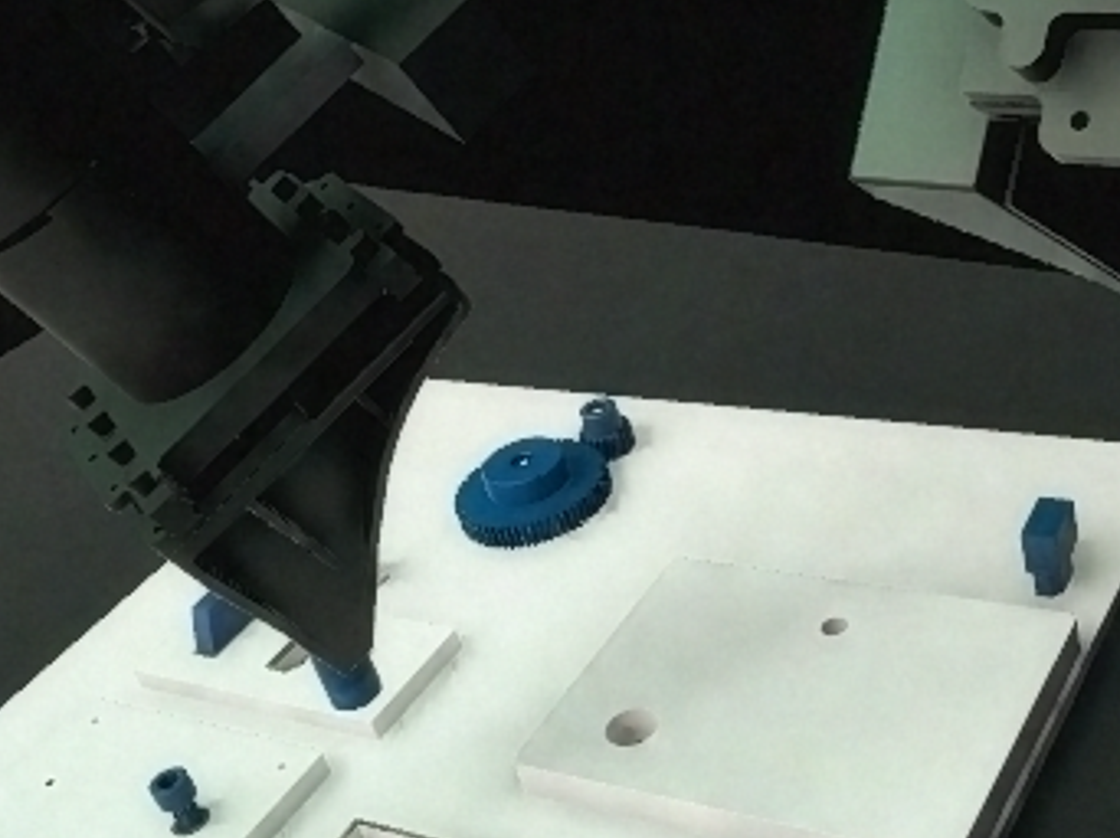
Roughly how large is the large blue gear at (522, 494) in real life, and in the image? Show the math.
True size ≈ 6.2 cm
Opposite edges: (457, 517), (608, 466)
Size in the image = √((608 − 457)² + (517 − 466)²) = 159 px
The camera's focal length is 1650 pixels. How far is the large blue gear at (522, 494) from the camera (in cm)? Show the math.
Distance from the camera = focal length × true size ÷ size in the image = 1650 × 6.2 ÷ 159 = 64.3 cm
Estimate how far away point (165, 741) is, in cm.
56.4
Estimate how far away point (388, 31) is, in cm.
39.2
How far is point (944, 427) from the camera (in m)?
0.64
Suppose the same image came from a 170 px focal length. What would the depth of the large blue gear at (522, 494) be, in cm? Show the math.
Distance from the camera = focal length × true size ÷ size in the image = 170 × 6.2 ÷ 159 = 6.6 cm
